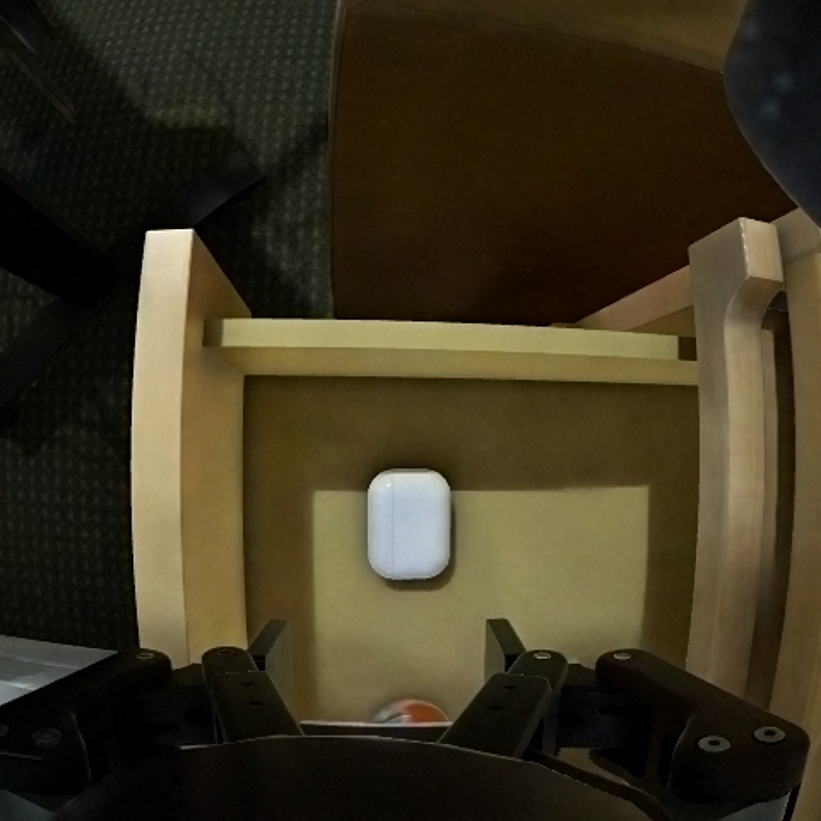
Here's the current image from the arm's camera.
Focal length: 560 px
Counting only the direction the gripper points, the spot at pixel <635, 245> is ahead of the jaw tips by 24.3 centimetres.
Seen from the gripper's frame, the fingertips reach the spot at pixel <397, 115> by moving 0.2 centimetres right, 23.0 centimetres up and 7.4 centimetres forward.
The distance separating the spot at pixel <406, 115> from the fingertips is 24.2 centimetres.
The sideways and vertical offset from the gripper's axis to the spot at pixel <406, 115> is 0.6 centimetres right and 23.0 centimetres up.
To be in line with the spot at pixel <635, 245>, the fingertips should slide 19.8 centimetres right.
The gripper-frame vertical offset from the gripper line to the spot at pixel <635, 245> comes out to 23.2 centimetres up.
